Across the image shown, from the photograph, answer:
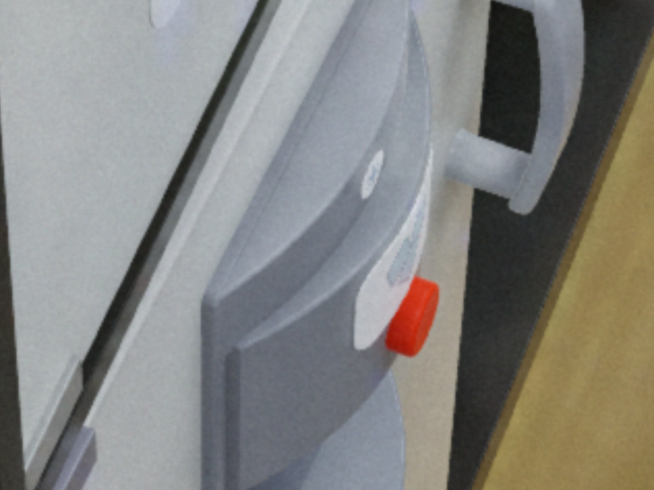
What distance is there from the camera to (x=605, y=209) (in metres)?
1.569

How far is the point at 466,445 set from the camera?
55.76 inches

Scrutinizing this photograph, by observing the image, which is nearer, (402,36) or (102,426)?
(102,426)

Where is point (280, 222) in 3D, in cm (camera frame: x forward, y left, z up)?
(87.8, 1.0, 0.5)

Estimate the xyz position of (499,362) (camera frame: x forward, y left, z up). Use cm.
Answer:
(143.6, -6.0, -4.1)

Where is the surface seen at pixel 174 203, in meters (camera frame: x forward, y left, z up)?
(0.828, 0.030, 0.008)

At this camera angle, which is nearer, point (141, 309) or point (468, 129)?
point (141, 309)

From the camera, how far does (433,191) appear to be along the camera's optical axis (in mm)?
1077

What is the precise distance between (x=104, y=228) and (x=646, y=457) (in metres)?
0.744

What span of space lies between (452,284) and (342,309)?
250 mm

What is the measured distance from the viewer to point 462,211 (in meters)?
1.128

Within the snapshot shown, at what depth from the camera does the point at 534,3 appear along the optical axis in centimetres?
101.0

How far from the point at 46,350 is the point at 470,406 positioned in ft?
2.180

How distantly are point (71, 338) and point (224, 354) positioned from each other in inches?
4.07

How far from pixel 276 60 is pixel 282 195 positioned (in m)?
0.034

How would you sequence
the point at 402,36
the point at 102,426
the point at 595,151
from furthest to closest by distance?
1. the point at 595,151
2. the point at 402,36
3. the point at 102,426

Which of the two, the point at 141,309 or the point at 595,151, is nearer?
the point at 141,309

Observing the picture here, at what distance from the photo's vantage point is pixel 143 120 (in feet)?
2.586

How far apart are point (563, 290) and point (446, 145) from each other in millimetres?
481

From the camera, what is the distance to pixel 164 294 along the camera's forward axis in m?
0.834

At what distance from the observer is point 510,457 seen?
150.5 cm

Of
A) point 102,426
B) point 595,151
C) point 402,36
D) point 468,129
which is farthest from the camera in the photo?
point 595,151

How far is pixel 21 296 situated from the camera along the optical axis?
0.740 meters
